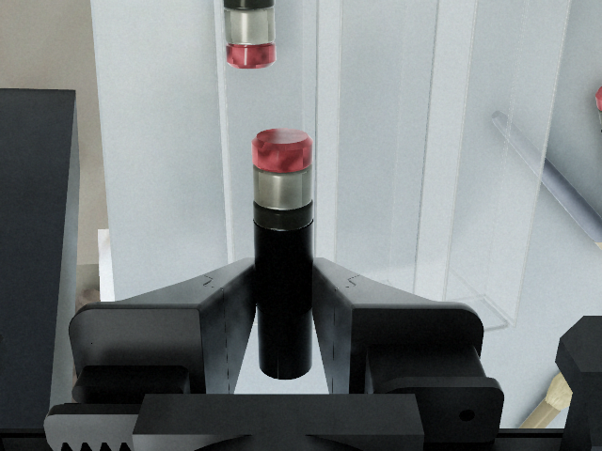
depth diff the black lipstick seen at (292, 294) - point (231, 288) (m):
0.03
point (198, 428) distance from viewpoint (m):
0.11
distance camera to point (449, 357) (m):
0.14
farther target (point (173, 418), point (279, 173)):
point (279, 173)
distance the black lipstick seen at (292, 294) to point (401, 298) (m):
0.06
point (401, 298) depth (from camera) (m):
0.14
